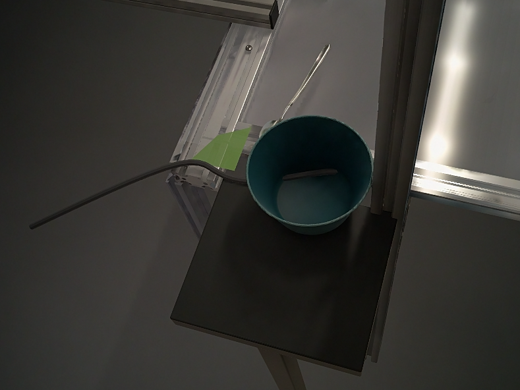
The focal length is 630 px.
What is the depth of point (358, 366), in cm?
66.7
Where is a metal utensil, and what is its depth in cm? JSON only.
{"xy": [309, 76], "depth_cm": 85.0}
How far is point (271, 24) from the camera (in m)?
0.888
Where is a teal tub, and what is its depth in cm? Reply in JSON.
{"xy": [327, 194], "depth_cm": 76.4}
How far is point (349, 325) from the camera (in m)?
0.689
